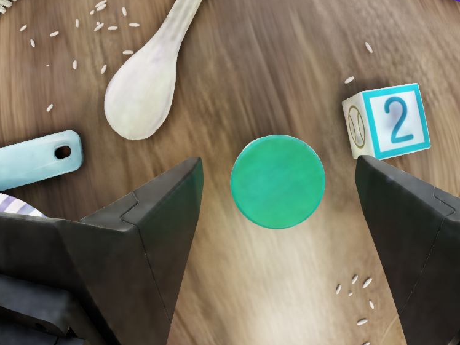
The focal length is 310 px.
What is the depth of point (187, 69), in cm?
15.2
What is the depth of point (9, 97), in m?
0.152
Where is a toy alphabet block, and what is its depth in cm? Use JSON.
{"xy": [400, 113], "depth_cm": 12.2}
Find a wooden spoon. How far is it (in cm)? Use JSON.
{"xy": [133, 105], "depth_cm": 15.1}
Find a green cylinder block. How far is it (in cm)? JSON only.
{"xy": [269, 165], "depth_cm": 9.2}
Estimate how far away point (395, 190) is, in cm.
7.9
